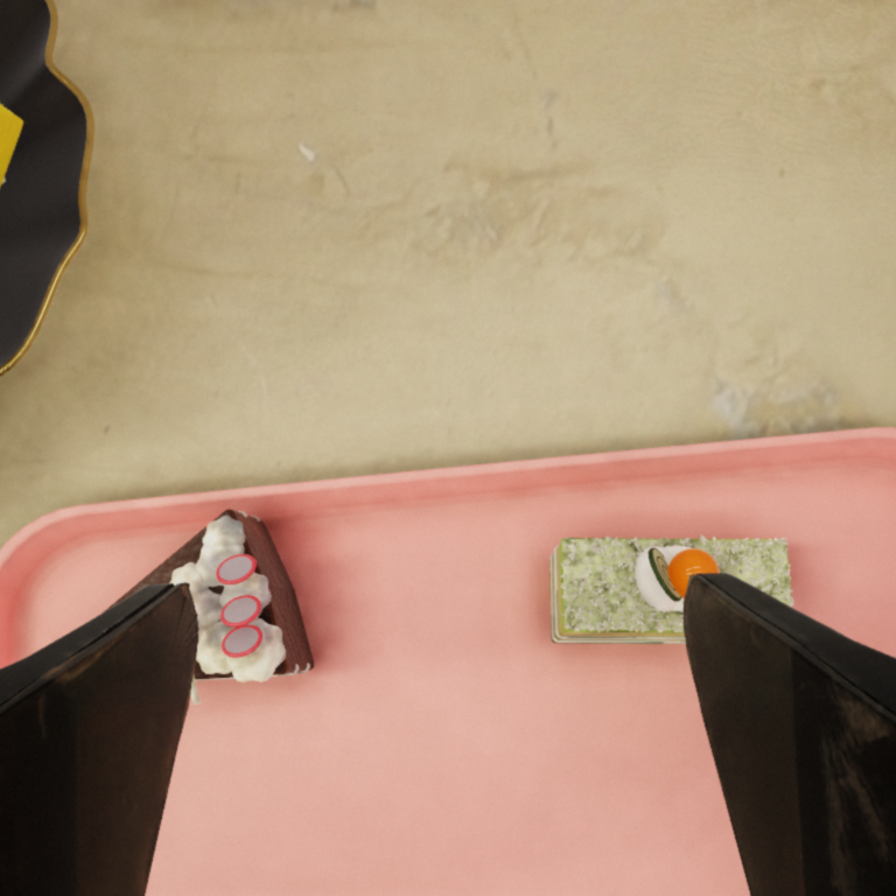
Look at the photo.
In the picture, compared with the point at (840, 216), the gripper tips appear lower.
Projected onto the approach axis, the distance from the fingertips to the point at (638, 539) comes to 7.6 centimetres.
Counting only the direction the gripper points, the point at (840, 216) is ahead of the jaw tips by 20.2 centimetres.
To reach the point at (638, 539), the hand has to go right.
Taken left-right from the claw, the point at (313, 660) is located 4.0 centimetres to the left.
